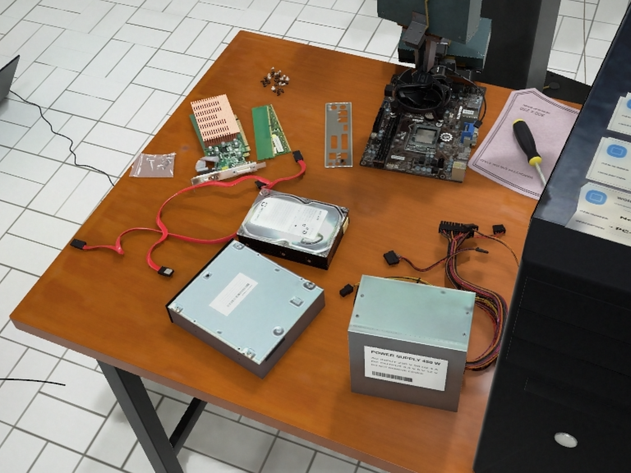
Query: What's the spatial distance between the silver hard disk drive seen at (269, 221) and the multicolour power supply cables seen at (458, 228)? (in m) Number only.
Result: 0.28
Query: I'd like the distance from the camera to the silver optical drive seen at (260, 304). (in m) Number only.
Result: 1.10
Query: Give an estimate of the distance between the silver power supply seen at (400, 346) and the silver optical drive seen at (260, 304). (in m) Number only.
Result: 0.25
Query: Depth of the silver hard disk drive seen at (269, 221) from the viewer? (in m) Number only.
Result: 1.20
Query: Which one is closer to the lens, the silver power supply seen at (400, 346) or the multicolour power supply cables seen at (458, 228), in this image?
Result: silver power supply
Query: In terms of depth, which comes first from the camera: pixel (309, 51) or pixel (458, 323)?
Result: pixel (458, 323)
